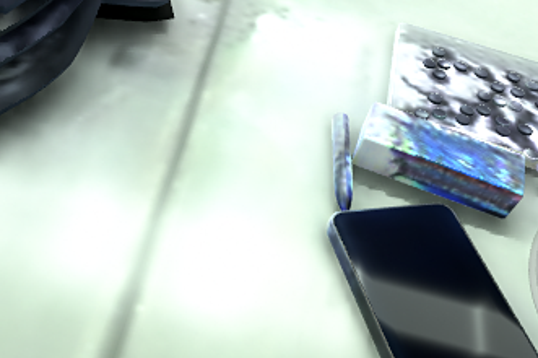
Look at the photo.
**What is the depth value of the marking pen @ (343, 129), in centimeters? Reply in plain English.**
The estimated depth of the marking pen @ (343, 129) from the camera is 37.7 cm.

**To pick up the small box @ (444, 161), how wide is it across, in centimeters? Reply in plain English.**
The small box @ (444, 161) measures 4.0 cm across.

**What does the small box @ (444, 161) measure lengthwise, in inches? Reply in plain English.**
The physical length of the small box @ (444, 161) comes to roughly 3.7 in.

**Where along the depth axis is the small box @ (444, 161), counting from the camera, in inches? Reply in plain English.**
The distance between the lens and the small box @ (444, 161) is 14.0 in.

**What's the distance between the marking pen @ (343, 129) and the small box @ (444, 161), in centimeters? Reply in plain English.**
Measured point to point, the marking pen @ (343, 129) and the small box @ (444, 161) are 6.0 cm apart.

